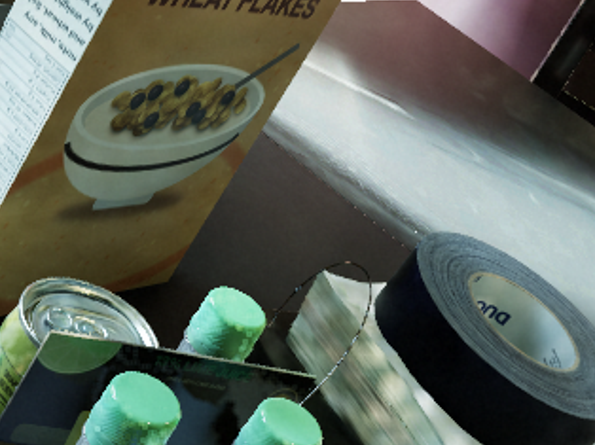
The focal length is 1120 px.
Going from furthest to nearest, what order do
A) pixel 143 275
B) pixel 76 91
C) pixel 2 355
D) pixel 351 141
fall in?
pixel 351 141, pixel 143 275, pixel 76 91, pixel 2 355

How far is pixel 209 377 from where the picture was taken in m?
0.396

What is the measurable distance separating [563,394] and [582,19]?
4.519 ft

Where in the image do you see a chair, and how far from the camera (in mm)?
[565, 53], 1905 mm

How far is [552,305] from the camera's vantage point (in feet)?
2.352

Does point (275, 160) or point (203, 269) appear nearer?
point (203, 269)

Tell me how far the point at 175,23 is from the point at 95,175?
0.318 feet

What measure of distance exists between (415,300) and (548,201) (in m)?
0.741

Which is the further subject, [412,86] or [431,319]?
[412,86]

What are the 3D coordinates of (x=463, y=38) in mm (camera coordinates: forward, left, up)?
(1832, -271, 301)

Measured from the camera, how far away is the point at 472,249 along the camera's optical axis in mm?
717

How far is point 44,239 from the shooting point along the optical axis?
59.9cm

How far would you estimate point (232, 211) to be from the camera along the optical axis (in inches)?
34.72

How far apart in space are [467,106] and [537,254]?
38.1 cm

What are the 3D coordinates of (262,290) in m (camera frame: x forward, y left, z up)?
(0.804, 0.025, -0.049)

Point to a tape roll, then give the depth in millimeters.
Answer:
(434, 317), 626 millimeters

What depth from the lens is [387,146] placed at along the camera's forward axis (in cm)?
120.1

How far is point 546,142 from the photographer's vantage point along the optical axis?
1.561 meters

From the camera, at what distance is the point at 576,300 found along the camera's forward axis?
1.120 m
